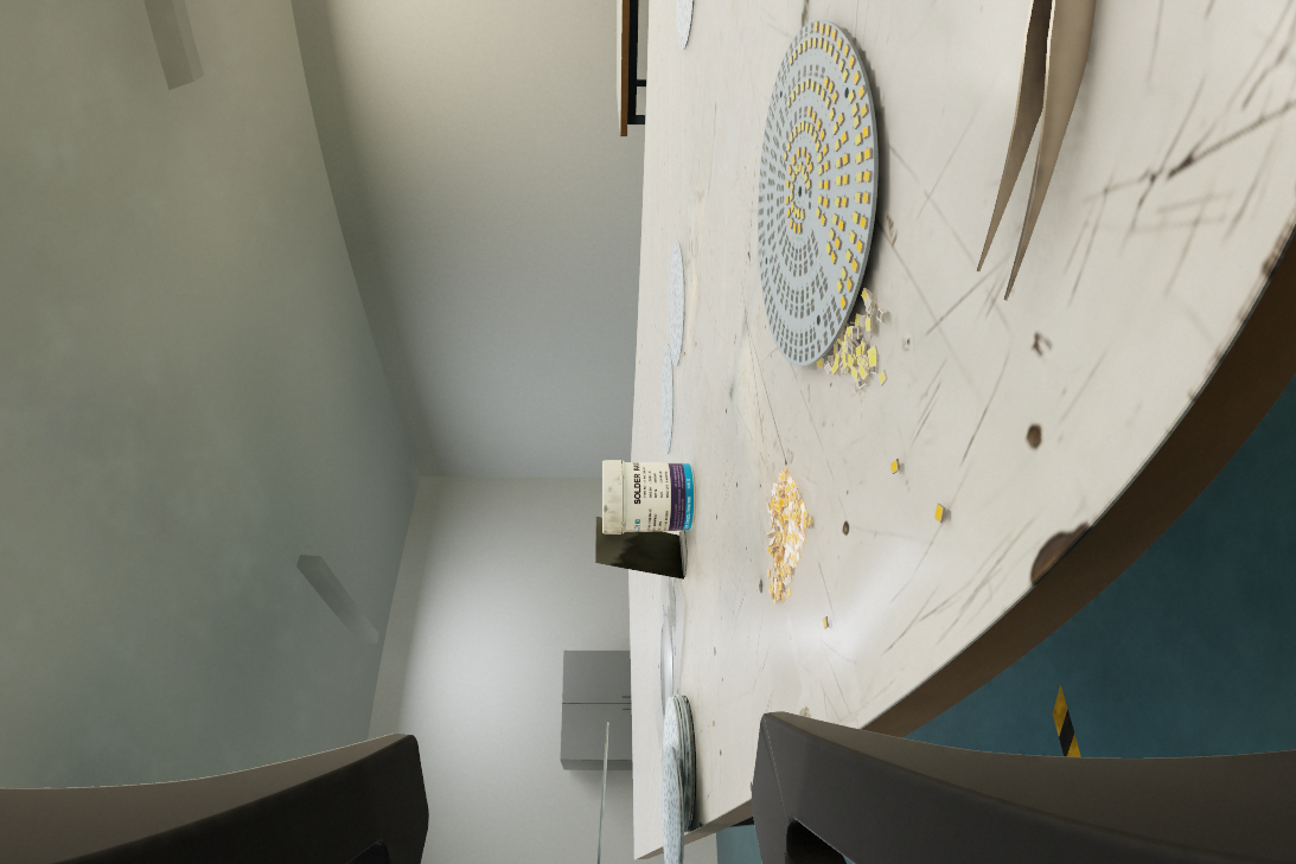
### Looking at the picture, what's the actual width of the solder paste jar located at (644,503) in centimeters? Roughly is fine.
Around 6 cm, I'd say.

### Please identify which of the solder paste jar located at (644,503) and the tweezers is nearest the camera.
The tweezers is nearer the lens.

